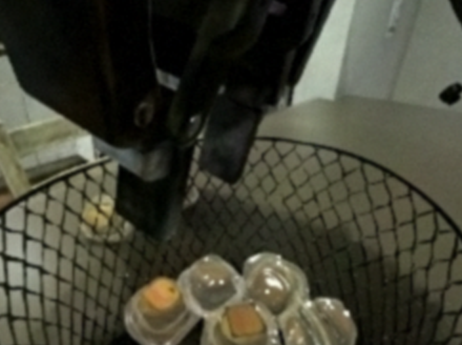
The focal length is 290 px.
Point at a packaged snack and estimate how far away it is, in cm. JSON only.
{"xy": [167, 304], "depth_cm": 16.5}
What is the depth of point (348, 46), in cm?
76.1
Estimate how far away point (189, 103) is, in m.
0.065
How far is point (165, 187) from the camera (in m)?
0.083
